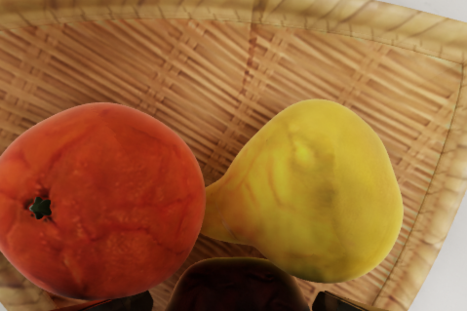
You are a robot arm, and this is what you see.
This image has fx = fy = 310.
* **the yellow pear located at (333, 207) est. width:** 5.8 cm
